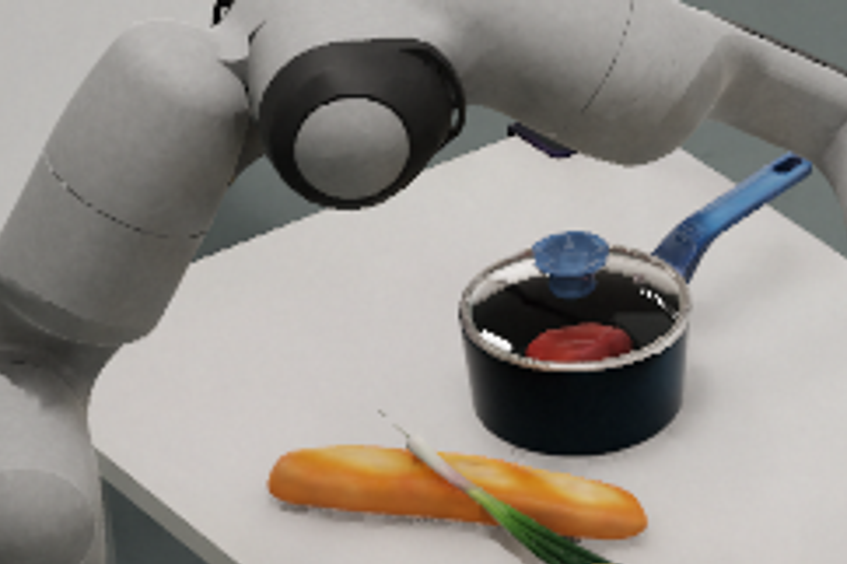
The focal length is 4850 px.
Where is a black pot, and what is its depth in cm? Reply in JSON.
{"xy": [523, 394], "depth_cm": 357.9}
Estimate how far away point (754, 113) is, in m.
3.084
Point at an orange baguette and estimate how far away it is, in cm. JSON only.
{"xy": [341, 478], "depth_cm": 353.6}
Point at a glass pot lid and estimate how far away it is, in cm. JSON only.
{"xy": [530, 317], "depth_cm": 358.9}
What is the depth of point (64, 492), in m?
2.939
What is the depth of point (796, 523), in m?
3.553
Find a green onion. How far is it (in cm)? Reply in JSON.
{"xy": [533, 537], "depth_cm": 350.0}
